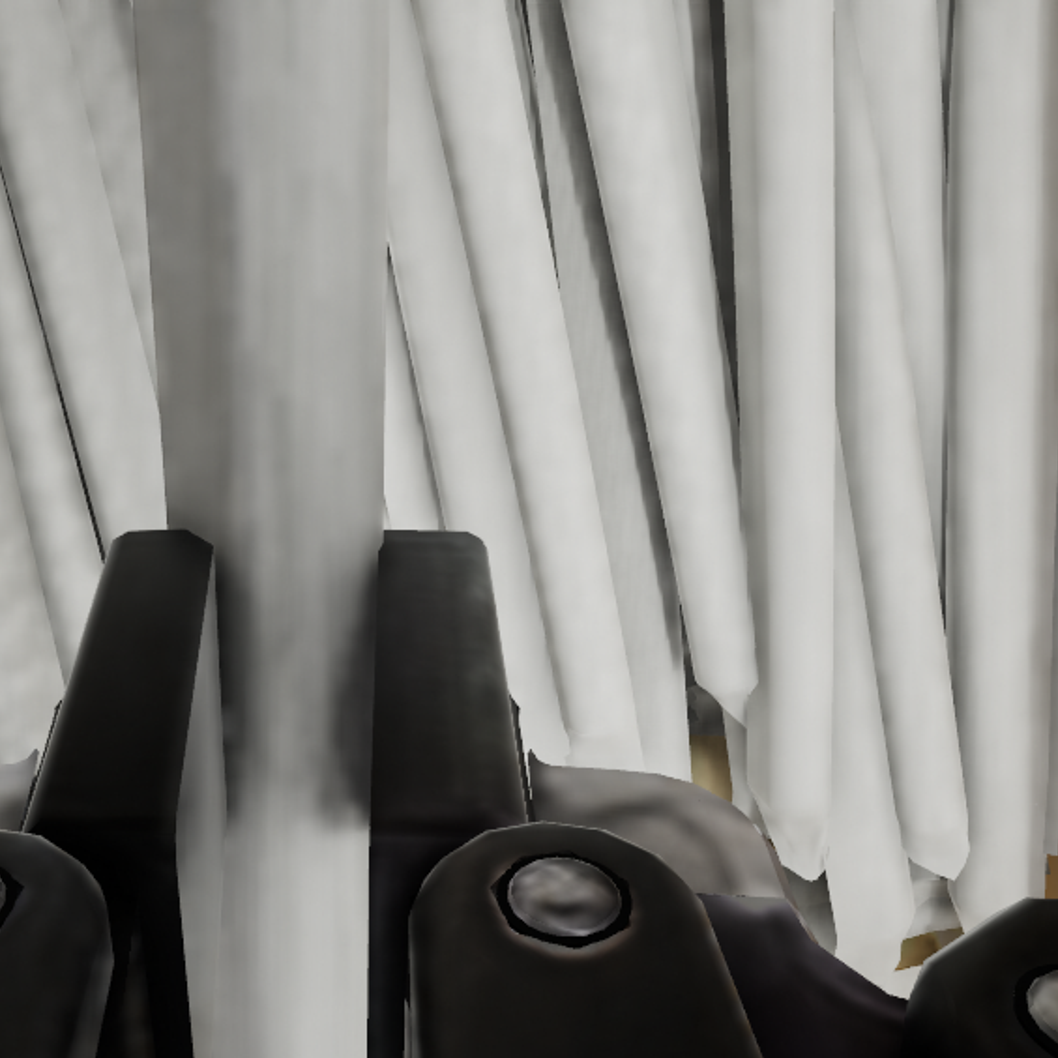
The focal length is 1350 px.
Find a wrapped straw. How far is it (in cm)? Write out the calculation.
Location: (690, 351)
Opposite edges: (635, 368), (726, 350)
Span in the image = √((726 − 635)² + (368 − 350)²) = 93 px
True span ≈ 1.4 cm
Depth = focal length × true span / span in the image = 1350 × 1.4 / 93 = 20.3 cm
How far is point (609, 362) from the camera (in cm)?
20.9
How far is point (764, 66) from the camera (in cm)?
17.3
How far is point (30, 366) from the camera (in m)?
0.202
